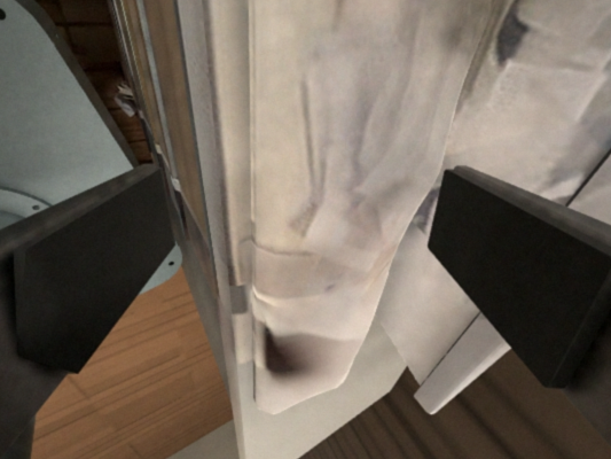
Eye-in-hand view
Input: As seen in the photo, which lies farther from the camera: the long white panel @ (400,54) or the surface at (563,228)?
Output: the long white panel @ (400,54)
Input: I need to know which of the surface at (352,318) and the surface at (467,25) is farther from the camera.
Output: the surface at (352,318)
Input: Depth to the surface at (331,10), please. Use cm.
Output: 7.6 cm
